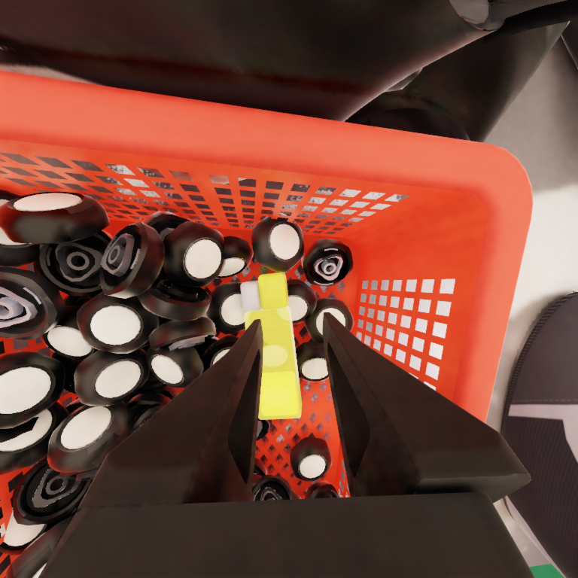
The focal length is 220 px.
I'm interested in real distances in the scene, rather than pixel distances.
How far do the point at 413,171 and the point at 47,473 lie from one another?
0.209 m

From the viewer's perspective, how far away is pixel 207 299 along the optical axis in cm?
10.6

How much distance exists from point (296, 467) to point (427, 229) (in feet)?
0.550

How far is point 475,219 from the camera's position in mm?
80

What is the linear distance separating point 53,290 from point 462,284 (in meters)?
0.165

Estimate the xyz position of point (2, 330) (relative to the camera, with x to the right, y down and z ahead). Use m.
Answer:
(-0.117, 0.017, 0.092)

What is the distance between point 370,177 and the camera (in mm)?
69

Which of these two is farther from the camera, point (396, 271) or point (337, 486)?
point (337, 486)

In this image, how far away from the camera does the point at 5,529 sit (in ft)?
0.346

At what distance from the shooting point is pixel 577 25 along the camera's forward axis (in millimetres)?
133

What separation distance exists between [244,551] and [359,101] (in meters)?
0.106

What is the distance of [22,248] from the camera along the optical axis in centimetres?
8.8

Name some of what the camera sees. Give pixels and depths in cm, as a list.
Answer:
- black dial [123,254]: 8.4 cm
- red plastic basket [489,221]: 7.7 cm

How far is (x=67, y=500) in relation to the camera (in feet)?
0.377

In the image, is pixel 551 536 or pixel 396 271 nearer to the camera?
pixel 396 271

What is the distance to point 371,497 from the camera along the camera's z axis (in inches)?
1.42

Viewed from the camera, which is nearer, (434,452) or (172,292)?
(434,452)

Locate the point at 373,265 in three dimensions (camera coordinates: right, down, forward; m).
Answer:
(0.051, -0.014, 0.135)
